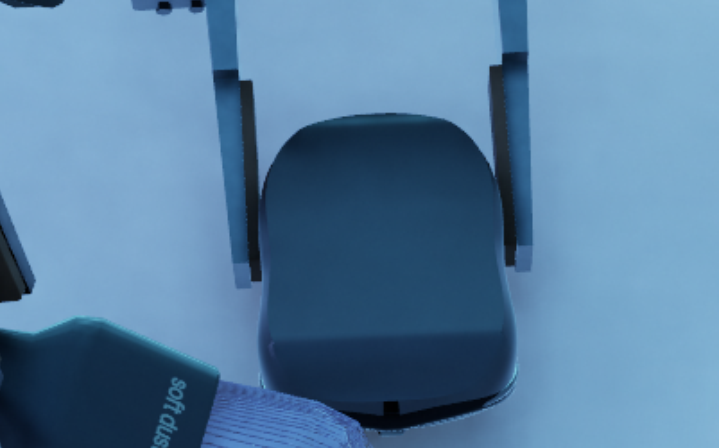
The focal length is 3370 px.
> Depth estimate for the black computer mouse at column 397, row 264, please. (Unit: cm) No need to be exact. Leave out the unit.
76
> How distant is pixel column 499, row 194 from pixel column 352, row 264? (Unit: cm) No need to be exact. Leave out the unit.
5
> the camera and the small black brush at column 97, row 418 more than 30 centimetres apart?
yes
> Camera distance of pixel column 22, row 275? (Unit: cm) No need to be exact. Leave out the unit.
62
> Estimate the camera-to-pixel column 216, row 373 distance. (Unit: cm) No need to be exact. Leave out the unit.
64
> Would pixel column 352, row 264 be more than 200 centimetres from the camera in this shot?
no
